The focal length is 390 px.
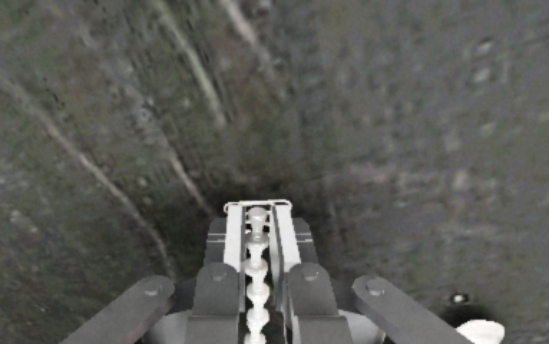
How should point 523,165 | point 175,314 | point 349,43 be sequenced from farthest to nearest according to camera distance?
point 523,165
point 349,43
point 175,314

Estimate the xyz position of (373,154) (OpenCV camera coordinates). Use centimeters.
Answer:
(4.0, -0.7, 16.7)

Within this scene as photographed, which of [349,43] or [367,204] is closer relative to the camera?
[349,43]

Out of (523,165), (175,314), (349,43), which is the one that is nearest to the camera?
(175,314)

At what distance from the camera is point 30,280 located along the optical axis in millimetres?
186

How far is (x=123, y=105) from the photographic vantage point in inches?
5.97

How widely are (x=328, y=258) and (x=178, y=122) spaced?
0.314 ft

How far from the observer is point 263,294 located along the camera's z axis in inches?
6.73

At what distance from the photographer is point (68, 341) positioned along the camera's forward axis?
89mm

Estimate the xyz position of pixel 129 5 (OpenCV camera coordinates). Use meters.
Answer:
(-0.050, -0.057, 0.137)

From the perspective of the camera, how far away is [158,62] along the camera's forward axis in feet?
0.478

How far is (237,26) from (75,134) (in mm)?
77

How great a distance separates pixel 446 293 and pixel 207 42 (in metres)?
0.167

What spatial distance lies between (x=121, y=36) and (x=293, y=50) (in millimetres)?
62

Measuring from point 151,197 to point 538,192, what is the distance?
16.9cm

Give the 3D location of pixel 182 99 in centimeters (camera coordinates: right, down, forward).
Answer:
(-3.6, -2.8, 15.2)

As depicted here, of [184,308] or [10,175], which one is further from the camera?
[10,175]

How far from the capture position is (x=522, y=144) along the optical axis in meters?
0.170

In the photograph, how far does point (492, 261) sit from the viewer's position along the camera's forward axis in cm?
19.6

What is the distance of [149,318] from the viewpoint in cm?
9.8

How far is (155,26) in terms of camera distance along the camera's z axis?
0.461 ft

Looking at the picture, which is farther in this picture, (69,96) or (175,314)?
(69,96)

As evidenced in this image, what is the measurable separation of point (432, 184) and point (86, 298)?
177mm
